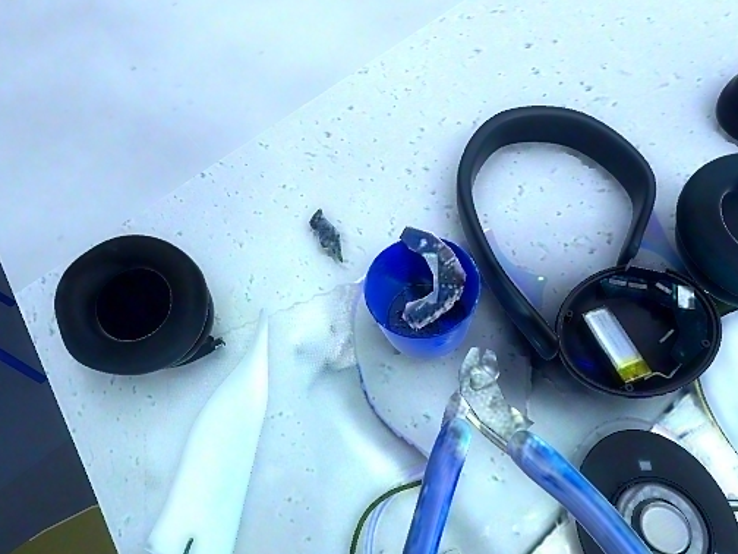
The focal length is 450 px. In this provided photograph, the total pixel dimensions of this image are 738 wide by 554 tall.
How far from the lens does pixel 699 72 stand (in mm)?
360

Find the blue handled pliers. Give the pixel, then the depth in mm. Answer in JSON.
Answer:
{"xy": [418, 544], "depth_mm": 138}

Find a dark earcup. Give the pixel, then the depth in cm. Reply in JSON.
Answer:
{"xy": [734, 227], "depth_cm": 25.7}

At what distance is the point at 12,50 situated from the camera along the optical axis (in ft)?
1.799

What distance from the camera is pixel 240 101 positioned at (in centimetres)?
43.6

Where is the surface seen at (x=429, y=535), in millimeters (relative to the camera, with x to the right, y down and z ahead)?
(20, 82, 139)

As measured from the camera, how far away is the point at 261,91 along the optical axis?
1.439ft

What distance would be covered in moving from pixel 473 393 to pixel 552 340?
3.73 inches

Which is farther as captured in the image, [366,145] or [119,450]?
[366,145]

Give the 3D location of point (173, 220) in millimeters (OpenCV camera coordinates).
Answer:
(-159, -45, 377)

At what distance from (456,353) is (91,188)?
13.85 inches

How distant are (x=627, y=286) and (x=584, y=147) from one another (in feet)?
0.398

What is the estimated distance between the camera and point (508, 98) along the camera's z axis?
0.381m

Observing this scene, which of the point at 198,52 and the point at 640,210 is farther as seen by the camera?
the point at 198,52

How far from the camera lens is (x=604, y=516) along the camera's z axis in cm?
13.8

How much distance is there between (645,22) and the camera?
399 millimetres

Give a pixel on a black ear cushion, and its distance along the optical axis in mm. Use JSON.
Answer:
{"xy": [142, 285], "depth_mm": 301}

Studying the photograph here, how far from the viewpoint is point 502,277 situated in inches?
10.43

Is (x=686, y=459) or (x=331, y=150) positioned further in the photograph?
(x=331, y=150)

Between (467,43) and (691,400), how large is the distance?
0.350 metres

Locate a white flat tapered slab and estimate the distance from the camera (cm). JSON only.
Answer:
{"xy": [229, 446], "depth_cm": 26.9}

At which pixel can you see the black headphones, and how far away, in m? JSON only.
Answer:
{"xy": [669, 320], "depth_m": 0.260}
